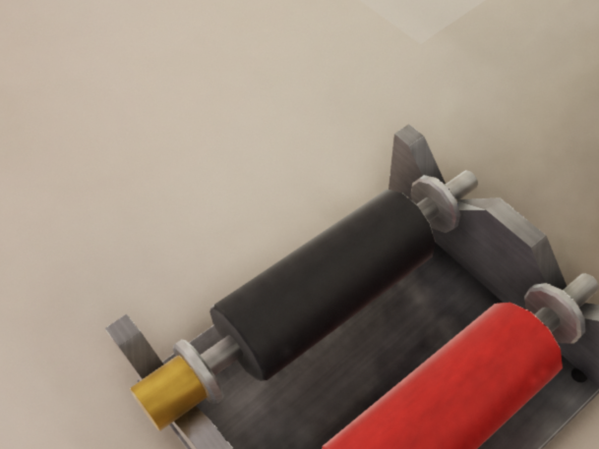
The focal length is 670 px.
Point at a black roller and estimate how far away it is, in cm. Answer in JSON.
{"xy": [253, 319], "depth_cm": 18.2}
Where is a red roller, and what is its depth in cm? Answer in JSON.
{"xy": [428, 415], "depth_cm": 16.9}
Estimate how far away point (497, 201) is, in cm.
20.8
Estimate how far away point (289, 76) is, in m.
0.30
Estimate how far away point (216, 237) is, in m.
0.25
